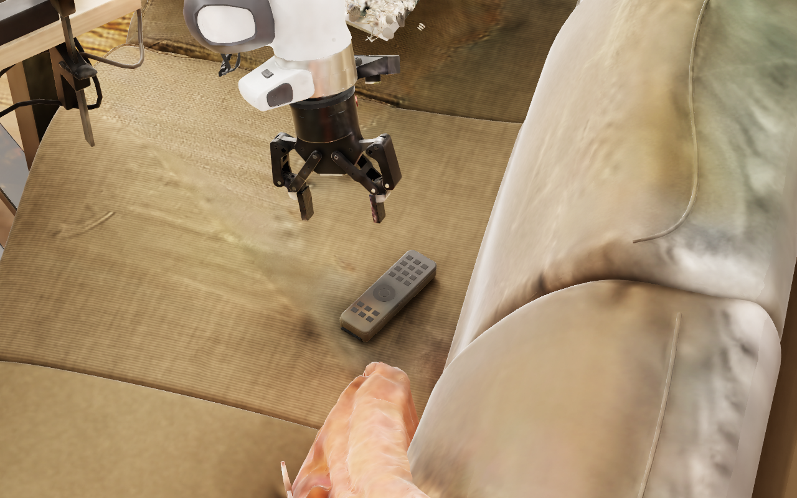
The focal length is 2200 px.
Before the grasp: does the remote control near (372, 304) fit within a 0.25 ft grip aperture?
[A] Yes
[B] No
[A]
